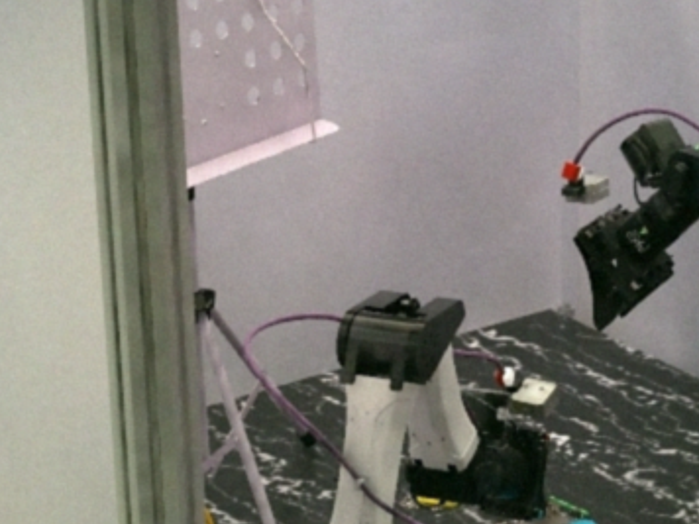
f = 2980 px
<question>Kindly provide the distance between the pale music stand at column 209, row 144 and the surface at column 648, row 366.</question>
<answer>Approx. 2.7 ft</answer>
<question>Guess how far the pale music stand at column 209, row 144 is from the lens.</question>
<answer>Approx. 11.0 ft</answer>
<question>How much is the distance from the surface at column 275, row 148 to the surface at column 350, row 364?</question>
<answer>Approx. 1.5 ft</answer>
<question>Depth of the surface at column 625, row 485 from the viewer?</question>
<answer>Approx. 11.6 ft</answer>
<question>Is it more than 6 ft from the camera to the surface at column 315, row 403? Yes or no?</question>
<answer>Yes</answer>
